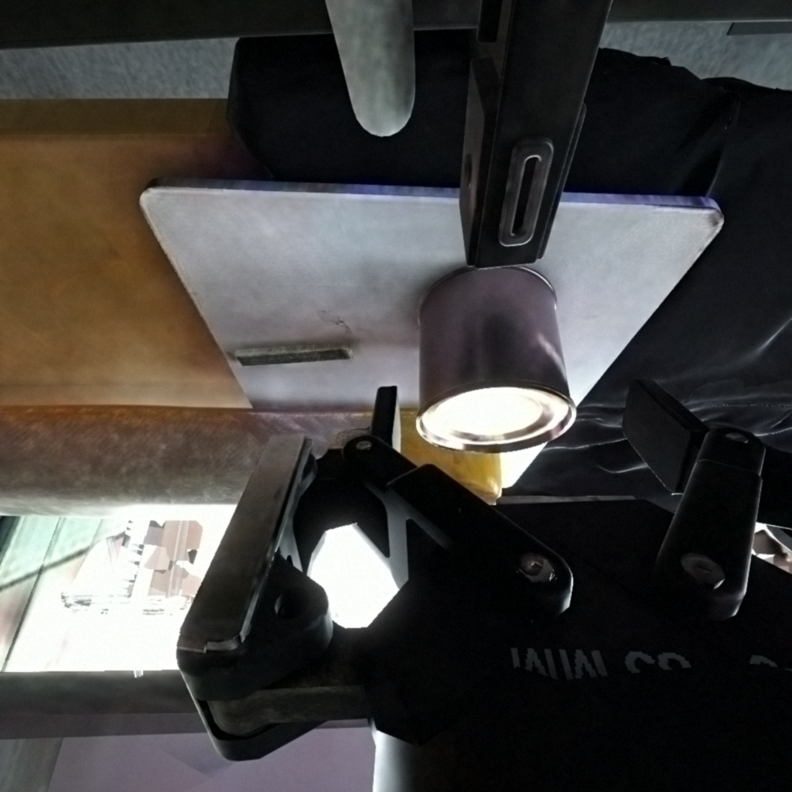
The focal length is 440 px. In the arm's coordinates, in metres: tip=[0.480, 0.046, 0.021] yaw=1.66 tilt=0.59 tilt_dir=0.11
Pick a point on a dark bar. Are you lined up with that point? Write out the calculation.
Dark bar: pixel (340, 351)
Where the gripper would land: (491, 312)
Error right in the picture: about -0.069 m
Error up in the picture: about -0.023 m
Picture right, in the arm's axes = (cos(yaw), sin(yaw)) = (cos(1.66), sin(1.66)) = (-0.089, 0.996)
Picture up, in the arm's axes = (-sin(yaw), cos(yaw)) = (-0.996, -0.089)
Move = error right * picture right + error up * picture up = -0.069 * (-0.089, 0.996) + (-0.023) * (-0.996, -0.089) = (0.029, -0.067) m
Goal = tip + move = (0.480, 0.046) + (0.029, -0.067) = (0.509, -0.021) m
Length of the move = sqrt(0.029^2 + (-0.067)^2) = 0.073 m
Lined up (within 0.02 m)? 0.073 >= 0.02, so no
